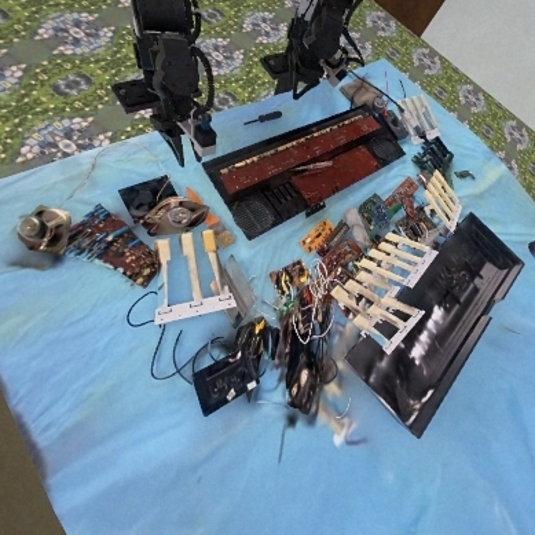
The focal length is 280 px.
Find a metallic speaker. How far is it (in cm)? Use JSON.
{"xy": [37, 228], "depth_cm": 51.5}
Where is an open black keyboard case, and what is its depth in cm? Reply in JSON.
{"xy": [244, 179], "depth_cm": 70.5}
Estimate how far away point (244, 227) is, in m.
0.686
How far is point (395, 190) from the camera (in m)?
0.877
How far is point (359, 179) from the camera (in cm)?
84.7
